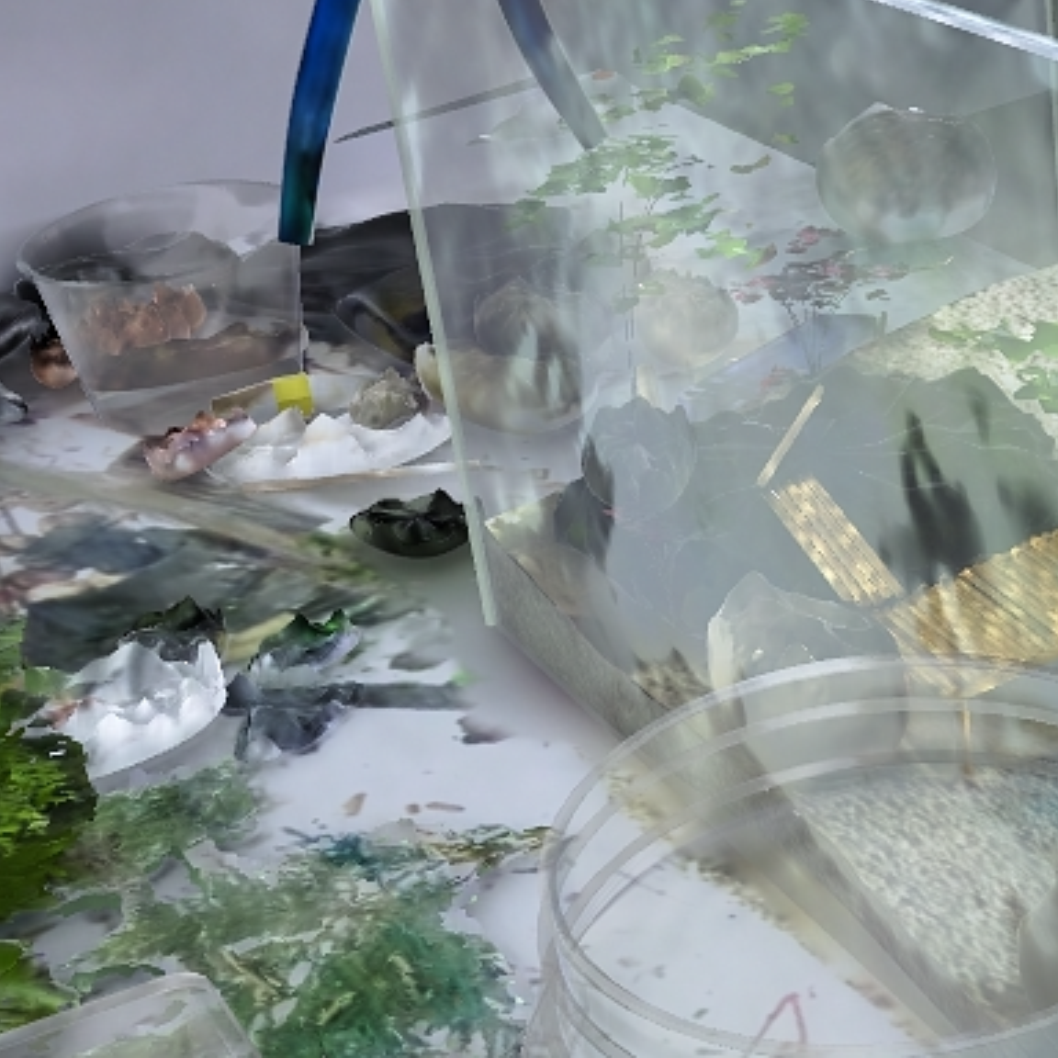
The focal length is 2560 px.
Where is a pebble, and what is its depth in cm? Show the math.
Pixel: (172, 458)
Edges: (151, 467), (245, 416)
Apparent span = sqrt((245 - 151)**2 + (467 - 416)**2) = 107 px
Real span ~ 4.0 cm
Depth = focal length * real span / apparent span = 2560 * 4.0 / 107 = 95.7 cm
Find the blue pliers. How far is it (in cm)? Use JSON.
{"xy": [329, 31], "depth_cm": 69.6}
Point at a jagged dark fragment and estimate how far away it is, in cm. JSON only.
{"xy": [422, 519], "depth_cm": 90.1}
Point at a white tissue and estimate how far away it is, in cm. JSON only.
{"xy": [343, 436], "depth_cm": 95.2}
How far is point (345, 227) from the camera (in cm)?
117.3
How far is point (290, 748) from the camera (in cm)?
78.6
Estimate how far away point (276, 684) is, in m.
0.82
